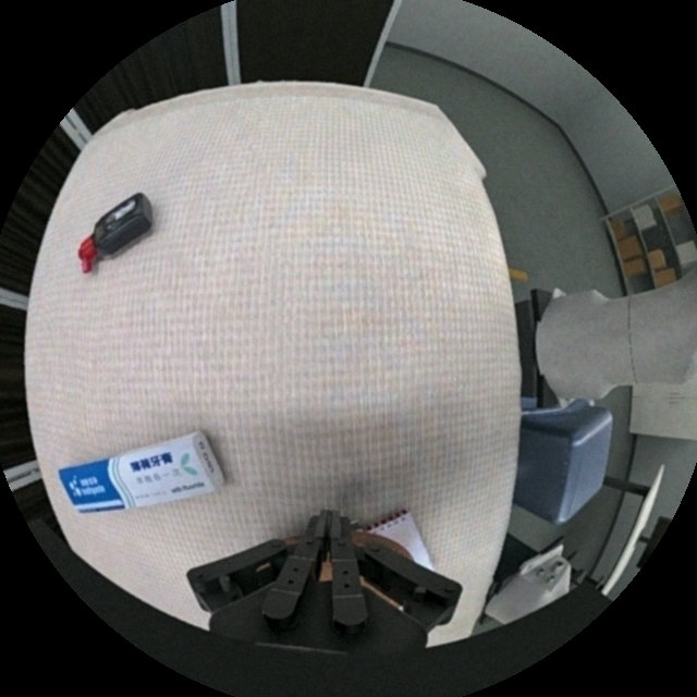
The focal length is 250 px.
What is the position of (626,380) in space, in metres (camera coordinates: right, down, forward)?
(0.325, 0.038, 0.163)

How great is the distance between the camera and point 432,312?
10.05 inches

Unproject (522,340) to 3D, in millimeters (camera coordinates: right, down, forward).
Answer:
(253, -12, 308)

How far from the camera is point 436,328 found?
0.255m

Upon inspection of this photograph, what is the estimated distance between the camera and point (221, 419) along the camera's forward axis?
0.676 ft

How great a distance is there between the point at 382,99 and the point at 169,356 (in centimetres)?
49.3

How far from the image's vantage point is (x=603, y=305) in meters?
0.193

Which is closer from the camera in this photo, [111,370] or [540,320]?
[111,370]

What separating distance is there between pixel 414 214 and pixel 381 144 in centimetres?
12.4

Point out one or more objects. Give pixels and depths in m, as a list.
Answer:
- small black bottle (136, 208): 0.166 m

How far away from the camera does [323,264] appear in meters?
0.235

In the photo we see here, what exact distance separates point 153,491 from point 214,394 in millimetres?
116

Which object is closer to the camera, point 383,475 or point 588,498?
point 383,475

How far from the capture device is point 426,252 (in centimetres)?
26.0

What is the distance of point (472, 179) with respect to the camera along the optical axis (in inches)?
11.44

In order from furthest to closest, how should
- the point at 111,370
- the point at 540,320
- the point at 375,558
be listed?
1. the point at 540,320
2. the point at 111,370
3. the point at 375,558

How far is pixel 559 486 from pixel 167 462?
56.6 cm

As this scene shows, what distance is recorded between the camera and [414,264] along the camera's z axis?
0.837 feet
